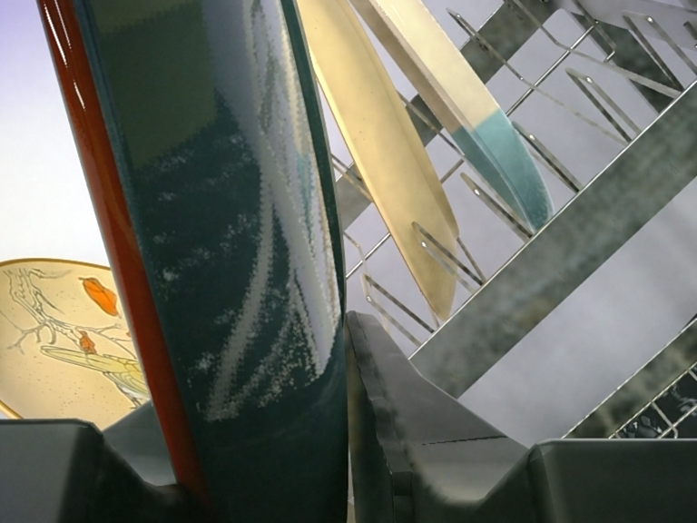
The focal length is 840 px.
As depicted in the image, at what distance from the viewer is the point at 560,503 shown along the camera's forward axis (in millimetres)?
36

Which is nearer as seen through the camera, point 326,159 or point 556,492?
point 556,492

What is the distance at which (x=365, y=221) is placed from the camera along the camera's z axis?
0.685m

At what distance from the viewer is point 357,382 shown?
119 mm

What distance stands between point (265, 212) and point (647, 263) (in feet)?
2.449

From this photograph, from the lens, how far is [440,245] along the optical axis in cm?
35.5

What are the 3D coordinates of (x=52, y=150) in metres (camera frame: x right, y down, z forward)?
(-0.215, -0.081, 0.611)

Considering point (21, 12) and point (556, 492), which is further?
point (21, 12)

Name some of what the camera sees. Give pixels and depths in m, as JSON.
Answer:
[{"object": "silver dish rack", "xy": [486, 321], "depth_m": 0.332}]

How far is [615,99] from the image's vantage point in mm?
713

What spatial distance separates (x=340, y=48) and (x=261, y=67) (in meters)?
0.272

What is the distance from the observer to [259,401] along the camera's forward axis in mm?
68

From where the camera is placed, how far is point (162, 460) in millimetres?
76

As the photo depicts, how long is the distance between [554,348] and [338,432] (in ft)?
2.283

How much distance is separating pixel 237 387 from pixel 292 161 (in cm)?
2.4

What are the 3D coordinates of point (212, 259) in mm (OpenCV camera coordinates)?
(-10, 0, 62)

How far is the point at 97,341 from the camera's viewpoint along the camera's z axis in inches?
19.20

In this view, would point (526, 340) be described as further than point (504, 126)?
Yes
